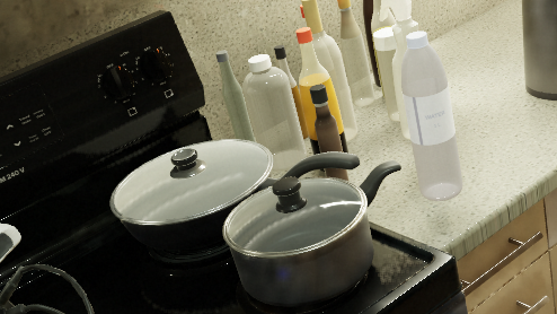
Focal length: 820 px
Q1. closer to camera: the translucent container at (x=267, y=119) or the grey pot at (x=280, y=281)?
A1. The grey pot.

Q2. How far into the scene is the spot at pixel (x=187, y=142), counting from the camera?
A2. 4.8 ft.

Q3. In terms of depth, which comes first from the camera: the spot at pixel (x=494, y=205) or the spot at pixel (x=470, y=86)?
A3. The spot at pixel (x=494, y=205).

